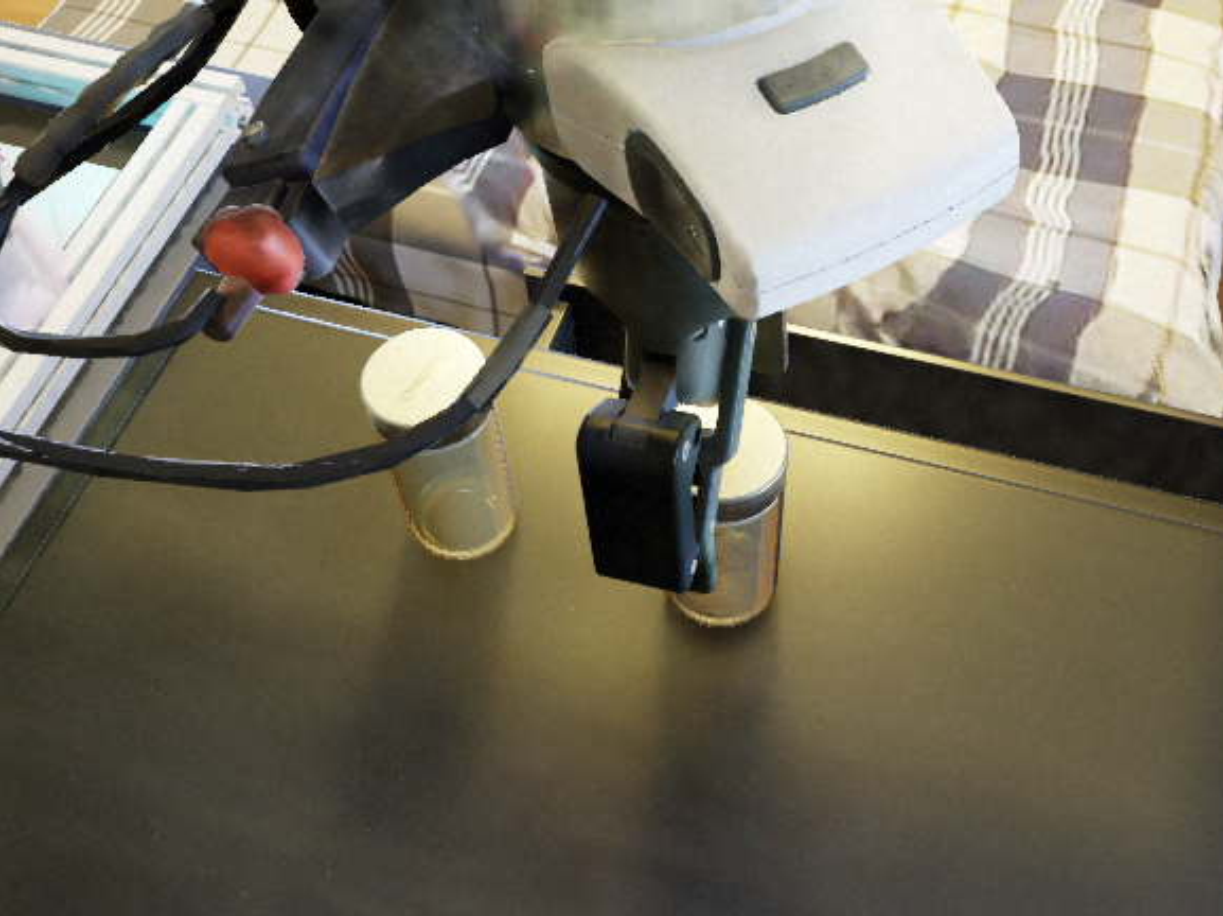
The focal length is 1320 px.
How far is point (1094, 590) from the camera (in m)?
0.505
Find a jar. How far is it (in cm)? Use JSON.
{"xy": [461, 514], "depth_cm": 48.6}
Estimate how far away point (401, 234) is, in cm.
145.6
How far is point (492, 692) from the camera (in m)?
0.487
